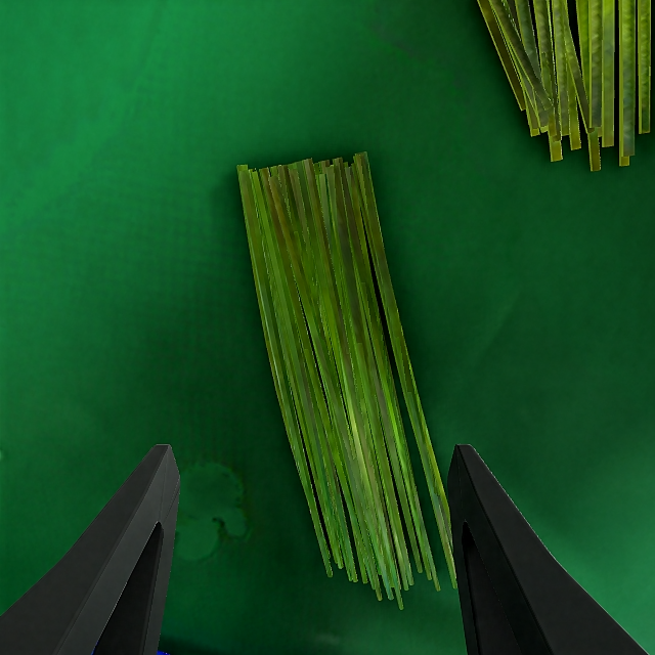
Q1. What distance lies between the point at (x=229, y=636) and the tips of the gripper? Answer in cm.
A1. 12.6 cm.

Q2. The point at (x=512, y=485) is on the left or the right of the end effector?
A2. Right.

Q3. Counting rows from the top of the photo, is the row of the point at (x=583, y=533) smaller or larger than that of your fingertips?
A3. Larger.

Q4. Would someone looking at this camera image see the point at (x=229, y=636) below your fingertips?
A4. Yes.

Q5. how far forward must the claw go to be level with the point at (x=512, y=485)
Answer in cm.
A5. 3.5 cm.

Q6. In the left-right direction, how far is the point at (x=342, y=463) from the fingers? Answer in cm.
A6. Right: 0.8 cm.

